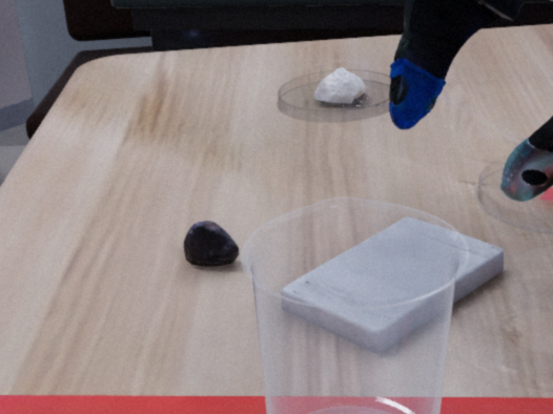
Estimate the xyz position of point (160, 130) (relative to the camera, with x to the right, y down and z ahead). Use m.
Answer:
(-0.088, -0.057, 0.703)

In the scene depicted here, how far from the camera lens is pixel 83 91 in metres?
0.80

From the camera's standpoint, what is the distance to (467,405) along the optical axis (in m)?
0.40

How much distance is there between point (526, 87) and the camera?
2.401 feet

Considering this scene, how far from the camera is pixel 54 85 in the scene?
1731 millimetres

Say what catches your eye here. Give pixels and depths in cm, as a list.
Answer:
- dark mineral (201, 248): 50.5 cm
- clear plastic beaker (392, 294): 37.0 cm

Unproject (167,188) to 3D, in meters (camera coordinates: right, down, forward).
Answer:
(-0.072, -0.012, 0.609)

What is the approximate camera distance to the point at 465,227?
21.22 inches

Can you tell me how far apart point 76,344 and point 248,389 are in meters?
0.10

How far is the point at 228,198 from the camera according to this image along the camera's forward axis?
1.938 feet

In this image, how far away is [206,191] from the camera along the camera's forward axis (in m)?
0.60

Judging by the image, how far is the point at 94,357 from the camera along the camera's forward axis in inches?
17.19

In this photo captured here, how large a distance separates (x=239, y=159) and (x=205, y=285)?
169 millimetres
